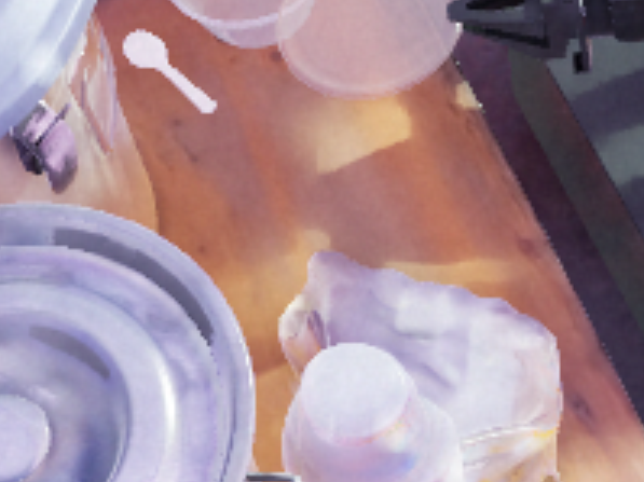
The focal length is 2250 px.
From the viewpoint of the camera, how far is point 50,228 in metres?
1.409

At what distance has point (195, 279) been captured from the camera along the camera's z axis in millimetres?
1365

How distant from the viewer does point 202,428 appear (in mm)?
1333

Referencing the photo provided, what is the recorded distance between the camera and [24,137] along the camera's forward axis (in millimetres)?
1436

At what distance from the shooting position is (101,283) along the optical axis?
139.7 centimetres

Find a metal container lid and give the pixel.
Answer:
[14, 380]

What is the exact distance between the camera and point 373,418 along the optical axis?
137.6 cm

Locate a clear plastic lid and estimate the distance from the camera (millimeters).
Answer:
(370, 43), 1689 millimeters

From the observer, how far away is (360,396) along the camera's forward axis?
1.382 metres
